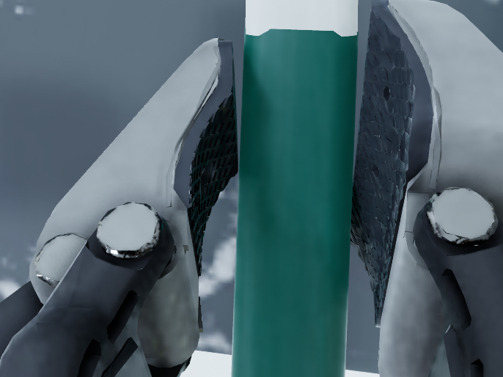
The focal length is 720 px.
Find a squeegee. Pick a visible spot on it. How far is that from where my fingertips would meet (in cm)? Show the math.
Where the fingertips would meet: pixel (299, 52), depth ≈ 13.5 cm
Squeegee: pixel (294, 22), depth ≈ 12.2 cm
Ahead = object depth - fingertip depth = 12.2 - 13.5 = -1.3 cm
Right of the fingertips ≈ -0.2 cm
Down from the fingertips ≈ -0.4 cm
Straight-line distance = √(ahead² + right² + down²) = √((-1.3)² + (-0.2)² + (-0.4)²) = 1.4 cm
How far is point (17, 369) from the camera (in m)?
0.069
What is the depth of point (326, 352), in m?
0.127
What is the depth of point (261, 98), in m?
0.124
